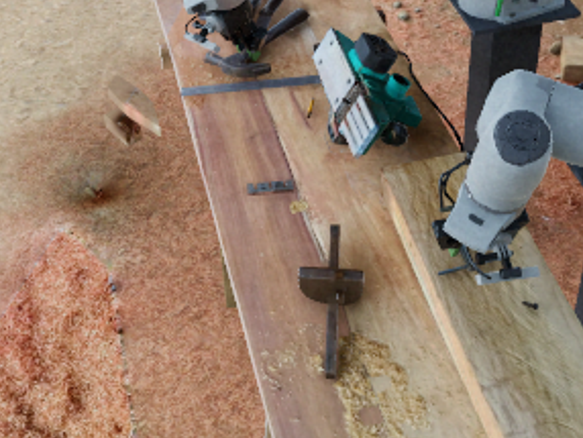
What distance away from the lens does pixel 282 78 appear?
2046 mm

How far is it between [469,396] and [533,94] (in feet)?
1.468

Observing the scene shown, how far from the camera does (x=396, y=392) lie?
58.39 inches

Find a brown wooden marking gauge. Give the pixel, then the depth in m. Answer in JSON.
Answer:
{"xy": [316, 288], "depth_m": 1.586}

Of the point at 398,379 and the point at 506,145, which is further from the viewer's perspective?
the point at 398,379

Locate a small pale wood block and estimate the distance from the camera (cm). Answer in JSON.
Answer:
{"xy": [577, 45], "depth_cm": 322.1}

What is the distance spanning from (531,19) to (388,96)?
1.713 feet

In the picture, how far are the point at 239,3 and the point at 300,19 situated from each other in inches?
10.78

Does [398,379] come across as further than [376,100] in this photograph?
No

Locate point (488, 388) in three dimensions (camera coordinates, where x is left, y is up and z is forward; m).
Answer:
(-0.264, -0.226, 1.411)

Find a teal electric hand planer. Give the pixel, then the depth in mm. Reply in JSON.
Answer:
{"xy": [380, 96], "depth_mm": 1804}

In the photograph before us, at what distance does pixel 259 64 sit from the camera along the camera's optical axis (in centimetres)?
205.4

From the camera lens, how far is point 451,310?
151.4 centimetres

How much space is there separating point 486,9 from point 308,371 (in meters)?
1.014

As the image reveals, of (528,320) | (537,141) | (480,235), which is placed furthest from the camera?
(528,320)

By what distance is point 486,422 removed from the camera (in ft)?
4.645

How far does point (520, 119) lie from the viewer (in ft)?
4.101

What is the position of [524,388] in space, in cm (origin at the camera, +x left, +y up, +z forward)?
(-31.2, -22.5, 140.8)

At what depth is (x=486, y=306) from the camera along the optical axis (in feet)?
4.975

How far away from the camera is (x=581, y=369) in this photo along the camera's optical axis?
4.688 feet
